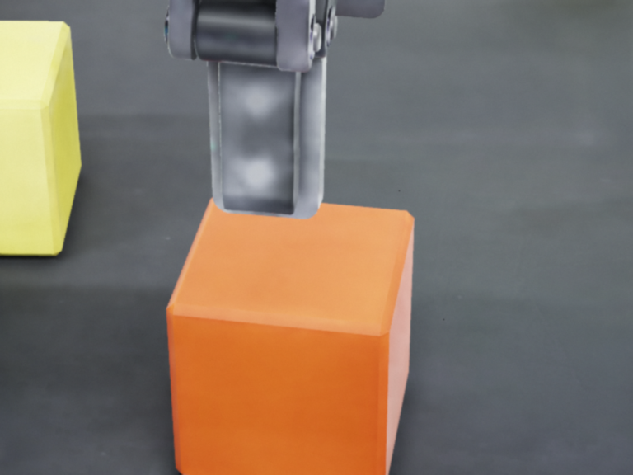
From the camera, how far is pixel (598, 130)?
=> The camera is separated from pixel (598, 130) by 55.3 cm.
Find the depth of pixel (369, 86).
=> Relative to the camera, pixel (369, 86) sits at a depth of 57.7 cm.
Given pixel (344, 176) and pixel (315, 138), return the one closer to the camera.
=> In the comparison between pixel (344, 176) and pixel (315, 138), the closer to the camera is pixel (315, 138).
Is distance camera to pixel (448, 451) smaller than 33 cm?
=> no
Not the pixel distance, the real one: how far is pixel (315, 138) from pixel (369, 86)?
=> The Euclidean distance from pixel (315, 138) to pixel (369, 86) measures 24.6 cm.
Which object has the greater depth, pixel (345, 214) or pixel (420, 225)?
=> Between pixel (345, 214) and pixel (420, 225), the object deeper in the scene is pixel (420, 225).
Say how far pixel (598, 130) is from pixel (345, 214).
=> The estimated distance from pixel (345, 214) to pixel (598, 130) is 16.1 cm.
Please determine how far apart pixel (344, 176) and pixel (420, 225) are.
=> The distance separating pixel (344, 176) and pixel (420, 225) is roughly 3.5 cm.
